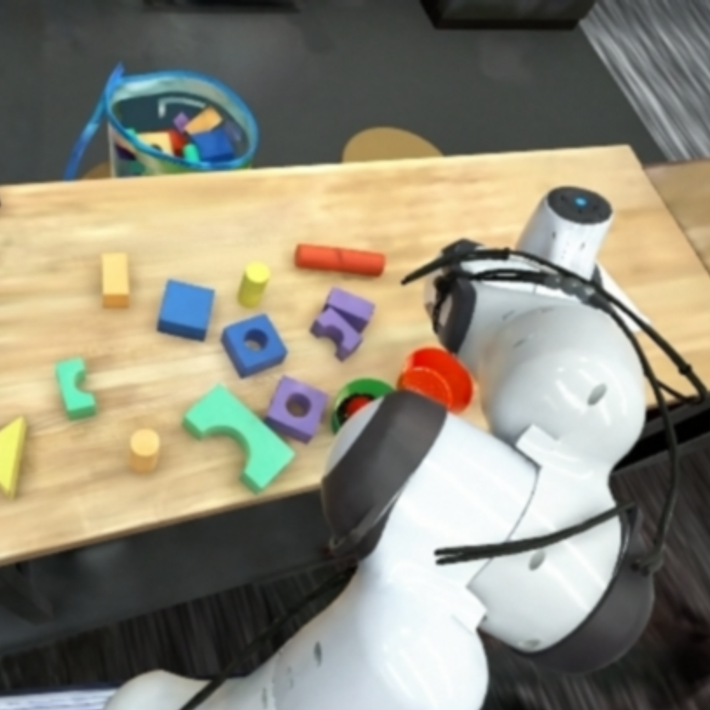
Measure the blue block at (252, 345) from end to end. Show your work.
True size ≈ 8.4 cm
Edges: (228, 357), (277, 333)
Size in the image = √((277 - 228)² + (357 - 333)²) = 55 px
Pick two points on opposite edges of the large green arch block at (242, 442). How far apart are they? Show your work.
True size ≈ 15.3 cm
Edges: (199, 401), (277, 475)
Size in the image = √((277 - 199)² + (475 - 401)²) = 108 px
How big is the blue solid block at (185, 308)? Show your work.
True size ≈ 8.3 cm
Edges: (179, 336), (192, 284)
Size in the image = √((192 - 179)² + (336 - 284)²) = 54 px
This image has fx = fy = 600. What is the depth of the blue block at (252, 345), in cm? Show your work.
Distance from the camera = focal length × true size / size in the image = 600 × 8.4 / 55 = 91.6 cm
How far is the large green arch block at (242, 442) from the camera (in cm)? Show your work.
Distance from the camera = focal length × true size / size in the image = 600 × 15.3 / 108 = 85.0 cm
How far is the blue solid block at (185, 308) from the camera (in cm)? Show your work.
Distance from the camera = focal length × true size / size in the image = 600 × 8.3 / 54 = 92.2 cm
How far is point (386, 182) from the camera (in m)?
1.17
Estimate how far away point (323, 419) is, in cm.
93.9
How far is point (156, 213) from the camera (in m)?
1.02
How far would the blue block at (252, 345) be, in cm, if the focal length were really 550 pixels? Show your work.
Distance from the camera = focal length × true size / size in the image = 550 × 8.4 / 55 = 84.0 cm
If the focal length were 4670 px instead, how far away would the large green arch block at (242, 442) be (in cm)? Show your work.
Distance from the camera = focal length × true size / size in the image = 4670 × 15.3 / 108 = 661.6 cm
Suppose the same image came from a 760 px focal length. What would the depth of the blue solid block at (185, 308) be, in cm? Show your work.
Distance from the camera = focal length × true size / size in the image = 760 × 8.3 / 54 = 116.8 cm
